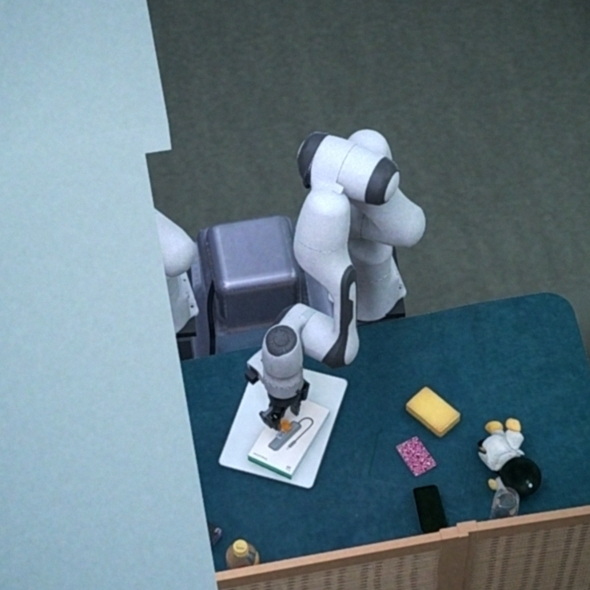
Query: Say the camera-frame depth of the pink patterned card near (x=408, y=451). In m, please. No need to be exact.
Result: 4.1 m.
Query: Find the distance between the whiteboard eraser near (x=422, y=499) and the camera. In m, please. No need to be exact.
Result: 4.0 m.
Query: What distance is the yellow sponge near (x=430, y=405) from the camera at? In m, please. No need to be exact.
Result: 4.2 m.
